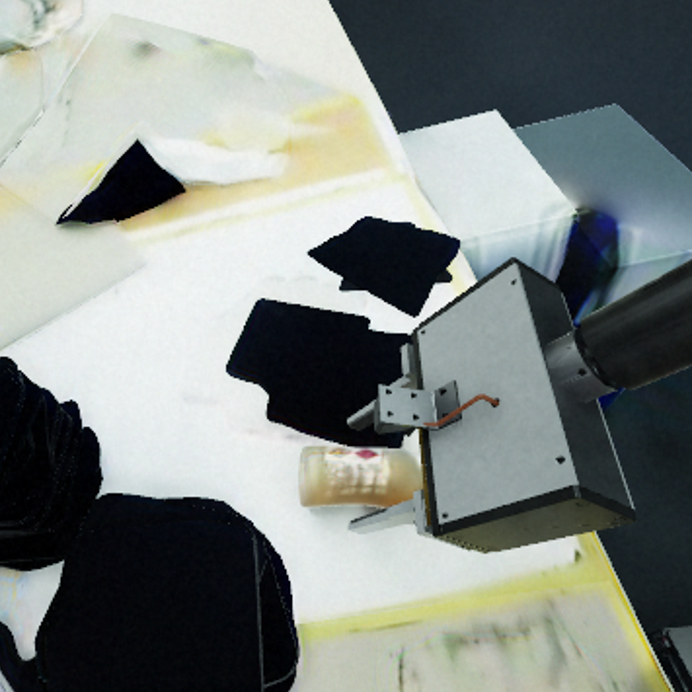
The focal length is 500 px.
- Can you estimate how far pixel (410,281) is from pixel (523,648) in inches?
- About 14.1in
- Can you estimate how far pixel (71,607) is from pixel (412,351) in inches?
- About 11.9in
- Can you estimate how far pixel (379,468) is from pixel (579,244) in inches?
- About 28.3in
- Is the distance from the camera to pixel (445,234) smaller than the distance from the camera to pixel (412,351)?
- No
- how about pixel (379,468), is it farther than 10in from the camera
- Yes
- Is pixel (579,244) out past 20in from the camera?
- Yes
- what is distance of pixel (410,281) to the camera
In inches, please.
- About 22.9in
